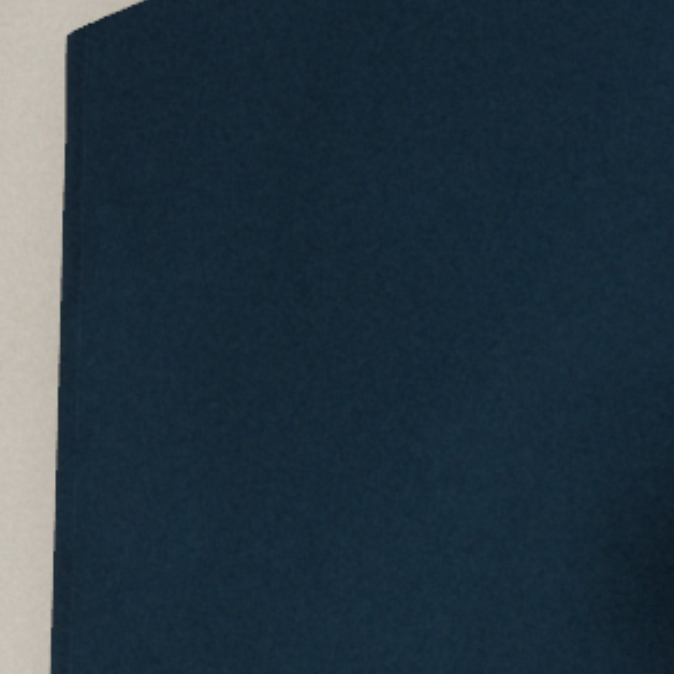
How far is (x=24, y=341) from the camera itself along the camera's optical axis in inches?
12.89

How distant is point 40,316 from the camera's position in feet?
1.063

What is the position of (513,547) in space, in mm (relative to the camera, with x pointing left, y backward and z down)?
(-25, -202, 30)

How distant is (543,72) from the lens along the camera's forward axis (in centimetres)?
20.9

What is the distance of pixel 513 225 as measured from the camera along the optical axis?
0.209m

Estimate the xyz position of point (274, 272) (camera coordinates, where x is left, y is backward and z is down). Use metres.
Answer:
(0.011, -0.245, -0.011)

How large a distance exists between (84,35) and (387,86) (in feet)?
0.294

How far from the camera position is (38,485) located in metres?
0.317

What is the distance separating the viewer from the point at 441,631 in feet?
0.684

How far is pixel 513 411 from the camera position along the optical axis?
20.5 cm

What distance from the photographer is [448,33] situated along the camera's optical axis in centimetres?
22.3

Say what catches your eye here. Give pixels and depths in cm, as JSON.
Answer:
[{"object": "notebook", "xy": [543, 381], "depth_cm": 20.2}]

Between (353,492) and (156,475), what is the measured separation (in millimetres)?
51
